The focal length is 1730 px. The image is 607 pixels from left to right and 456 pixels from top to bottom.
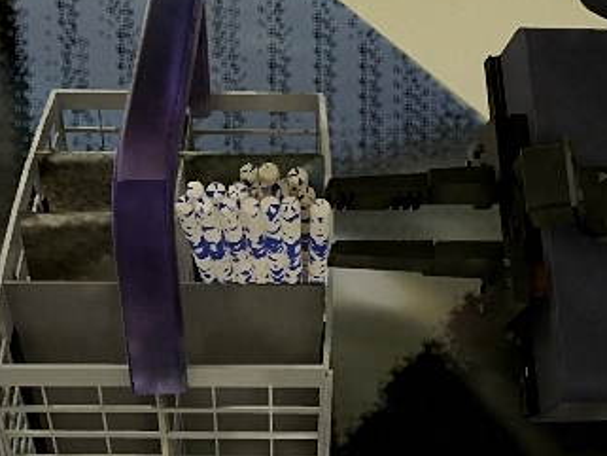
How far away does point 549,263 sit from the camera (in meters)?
0.638

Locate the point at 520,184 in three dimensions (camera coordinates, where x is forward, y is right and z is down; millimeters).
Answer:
(623, 78, -16)

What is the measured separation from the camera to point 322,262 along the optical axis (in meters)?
0.678

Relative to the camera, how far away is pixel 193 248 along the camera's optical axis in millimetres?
666

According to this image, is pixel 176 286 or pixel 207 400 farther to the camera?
pixel 207 400

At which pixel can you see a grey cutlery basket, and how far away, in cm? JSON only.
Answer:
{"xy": [201, 426], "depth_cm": 75.3}

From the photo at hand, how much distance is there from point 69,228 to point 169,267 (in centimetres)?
13.4

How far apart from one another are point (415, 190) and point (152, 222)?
10.1cm

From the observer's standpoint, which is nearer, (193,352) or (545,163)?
(545,163)

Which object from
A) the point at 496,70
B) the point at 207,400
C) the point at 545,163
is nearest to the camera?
the point at 545,163

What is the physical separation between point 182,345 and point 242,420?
4.07 inches

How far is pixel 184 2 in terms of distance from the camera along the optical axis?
0.710 meters

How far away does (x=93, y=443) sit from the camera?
76.4 centimetres

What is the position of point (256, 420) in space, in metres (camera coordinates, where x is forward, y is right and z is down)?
(0.749, -0.021, 0.084)

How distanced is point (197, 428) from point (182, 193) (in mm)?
107

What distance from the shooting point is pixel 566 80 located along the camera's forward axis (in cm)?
66.3

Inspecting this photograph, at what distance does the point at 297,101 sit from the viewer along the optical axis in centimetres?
83.4

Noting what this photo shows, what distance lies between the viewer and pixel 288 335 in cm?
72.1
